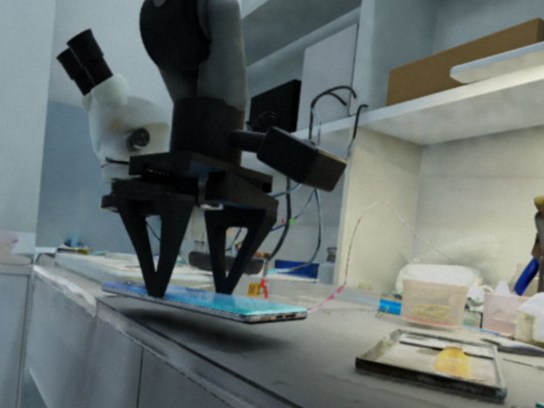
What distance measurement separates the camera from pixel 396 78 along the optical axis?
745 millimetres

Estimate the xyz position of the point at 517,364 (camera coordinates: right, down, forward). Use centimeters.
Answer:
(17.8, 12.2, 35.7)

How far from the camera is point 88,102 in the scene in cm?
69.3

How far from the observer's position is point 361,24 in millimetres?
804

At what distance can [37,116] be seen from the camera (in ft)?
2.69

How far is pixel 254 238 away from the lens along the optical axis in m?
0.36

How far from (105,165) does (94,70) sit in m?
0.14

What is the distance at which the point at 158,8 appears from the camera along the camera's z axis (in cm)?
31.9

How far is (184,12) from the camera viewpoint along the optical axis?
0.31 meters

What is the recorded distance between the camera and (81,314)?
484 millimetres

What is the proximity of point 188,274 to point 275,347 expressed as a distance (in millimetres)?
315

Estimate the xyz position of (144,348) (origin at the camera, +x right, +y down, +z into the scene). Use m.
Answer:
(-0.102, 0.115, 0.334)

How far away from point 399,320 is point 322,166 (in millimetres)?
337

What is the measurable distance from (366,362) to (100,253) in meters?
0.73

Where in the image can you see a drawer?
(71, 383)

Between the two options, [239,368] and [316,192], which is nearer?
[239,368]

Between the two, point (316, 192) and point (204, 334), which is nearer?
point (204, 334)

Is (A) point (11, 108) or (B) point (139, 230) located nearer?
(B) point (139, 230)
